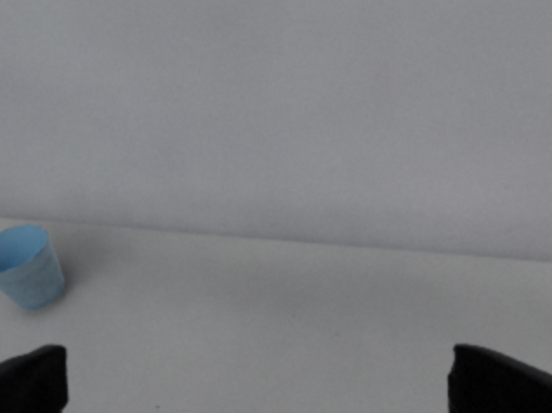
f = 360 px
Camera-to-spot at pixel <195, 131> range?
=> 16.1 inches
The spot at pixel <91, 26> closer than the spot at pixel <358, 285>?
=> yes
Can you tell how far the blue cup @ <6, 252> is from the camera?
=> 16.1 inches
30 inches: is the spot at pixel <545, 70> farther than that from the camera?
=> no
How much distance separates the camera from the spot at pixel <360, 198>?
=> 17.6 inches
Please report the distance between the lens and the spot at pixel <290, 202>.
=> 18.2 inches
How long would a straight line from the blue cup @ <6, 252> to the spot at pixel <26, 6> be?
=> 10.8 inches
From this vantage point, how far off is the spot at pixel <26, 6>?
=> 13.2 inches
